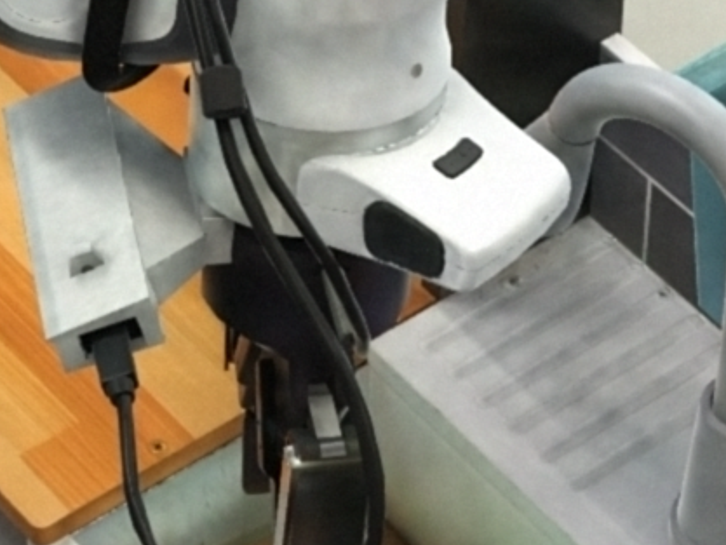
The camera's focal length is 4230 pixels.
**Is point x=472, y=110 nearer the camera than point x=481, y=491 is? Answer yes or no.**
Yes

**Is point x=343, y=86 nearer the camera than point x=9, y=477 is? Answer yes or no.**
Yes

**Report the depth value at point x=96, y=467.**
1.66 m

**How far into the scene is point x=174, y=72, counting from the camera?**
1.81 m

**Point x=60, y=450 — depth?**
1.66 m

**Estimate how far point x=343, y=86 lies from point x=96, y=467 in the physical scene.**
0.31 m

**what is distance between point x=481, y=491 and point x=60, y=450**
0.17 m

